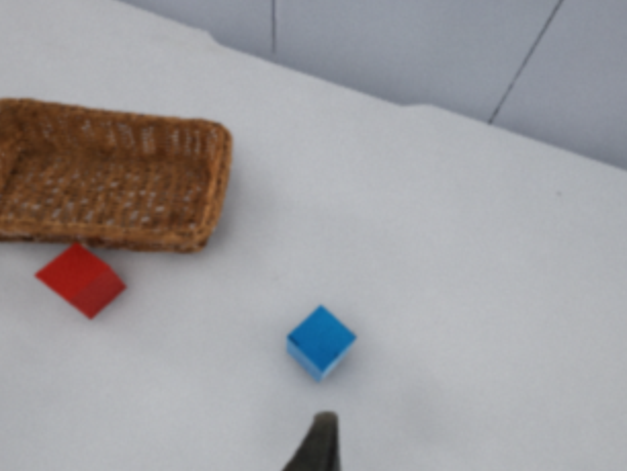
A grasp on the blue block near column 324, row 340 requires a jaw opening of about 60mm.
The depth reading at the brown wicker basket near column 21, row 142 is 464mm.
